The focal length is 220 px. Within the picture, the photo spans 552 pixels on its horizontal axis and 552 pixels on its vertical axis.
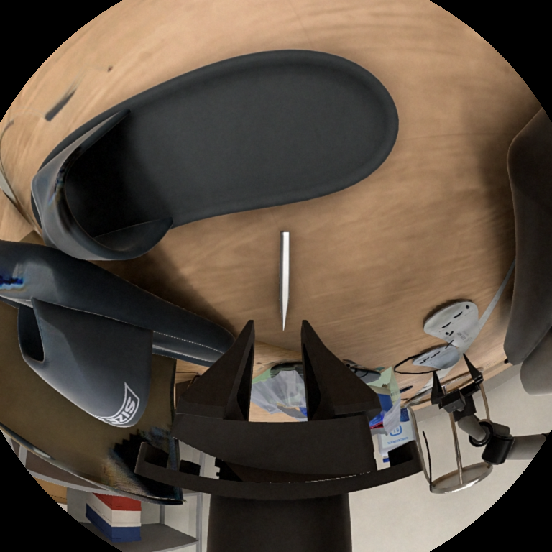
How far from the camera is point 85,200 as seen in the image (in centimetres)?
10.2

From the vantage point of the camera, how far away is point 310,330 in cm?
12.1

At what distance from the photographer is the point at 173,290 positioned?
0.636 ft

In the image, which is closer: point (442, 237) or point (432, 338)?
point (442, 237)

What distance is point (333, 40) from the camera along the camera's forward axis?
0.201ft

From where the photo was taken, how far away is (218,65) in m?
0.06

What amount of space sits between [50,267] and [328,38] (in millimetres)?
181

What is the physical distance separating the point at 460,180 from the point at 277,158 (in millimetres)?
138

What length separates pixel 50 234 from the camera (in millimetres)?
63

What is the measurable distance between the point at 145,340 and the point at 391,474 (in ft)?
0.49

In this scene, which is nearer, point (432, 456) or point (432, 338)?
point (432, 338)

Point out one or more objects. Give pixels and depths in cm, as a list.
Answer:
- silver tweezers [286, 283]: 17.6 cm
- grey insole [456, 327]: 25.5 cm
- dark grey slide sandal [79, 330]: 7.7 cm

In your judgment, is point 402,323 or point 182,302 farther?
point 402,323

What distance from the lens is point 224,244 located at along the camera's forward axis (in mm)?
157

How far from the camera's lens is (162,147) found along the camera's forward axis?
8.8cm

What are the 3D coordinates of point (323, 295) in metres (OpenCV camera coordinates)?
(0.044, 0.018, 0.198)

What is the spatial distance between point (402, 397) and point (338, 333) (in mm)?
669

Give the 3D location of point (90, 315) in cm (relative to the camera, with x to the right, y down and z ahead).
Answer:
(-10.3, 2.2, 8.9)
